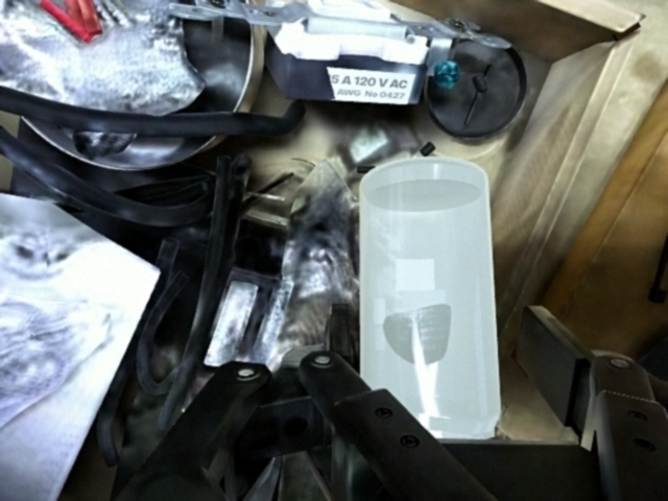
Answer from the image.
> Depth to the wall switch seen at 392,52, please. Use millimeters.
137 mm
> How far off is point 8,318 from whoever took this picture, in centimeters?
15.3 cm
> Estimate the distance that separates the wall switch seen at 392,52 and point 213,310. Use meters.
0.107 m
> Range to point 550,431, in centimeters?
22.9 cm
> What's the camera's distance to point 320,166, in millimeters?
171 mm
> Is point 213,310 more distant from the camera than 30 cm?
No
